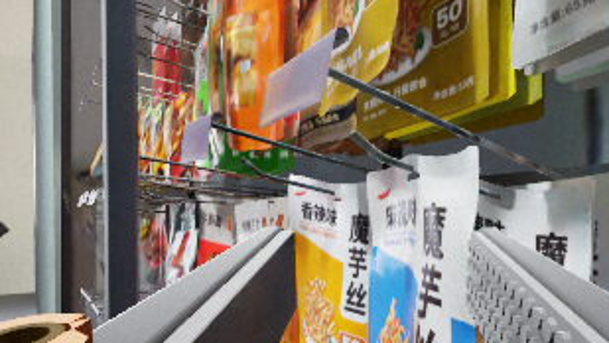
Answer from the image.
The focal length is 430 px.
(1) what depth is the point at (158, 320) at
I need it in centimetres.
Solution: Estimated at 5.2 cm.
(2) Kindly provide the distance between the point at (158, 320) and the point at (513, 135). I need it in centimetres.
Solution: Somewhere around 55.7 cm.
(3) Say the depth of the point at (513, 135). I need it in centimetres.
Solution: Somewhere near 52.4 cm.
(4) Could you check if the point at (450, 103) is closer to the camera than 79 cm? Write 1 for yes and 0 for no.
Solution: 1
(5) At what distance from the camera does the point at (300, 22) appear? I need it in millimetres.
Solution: Close to 626 mm.
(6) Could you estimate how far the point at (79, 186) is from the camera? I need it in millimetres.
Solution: Approximately 1605 mm.
